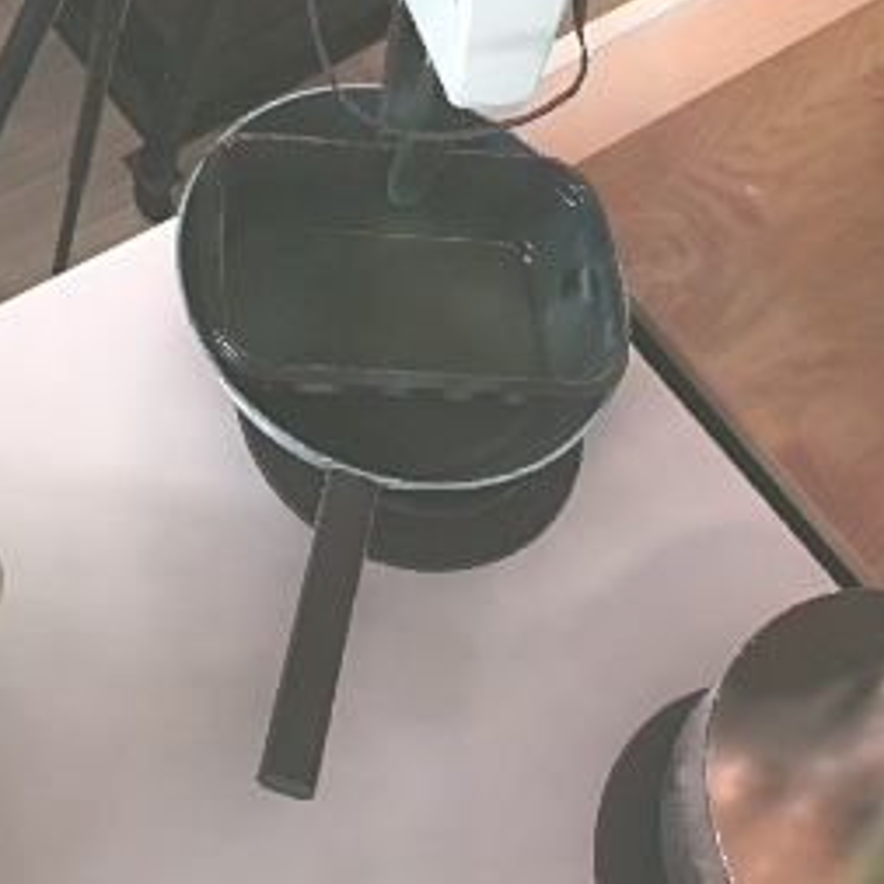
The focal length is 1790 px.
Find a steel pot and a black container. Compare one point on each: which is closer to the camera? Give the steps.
Steel pot: pixel (679, 843), depth ≈ 80.6 cm
Black container: pixel (462, 256), depth ≈ 97.7 cm
Depths: 80.6 < 97.7
Closer to the camera: steel pot
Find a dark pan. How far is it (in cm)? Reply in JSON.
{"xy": [445, 428], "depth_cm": 92.9}
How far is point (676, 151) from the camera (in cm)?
107.4
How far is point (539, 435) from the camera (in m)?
0.922
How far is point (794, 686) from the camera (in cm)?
80.0
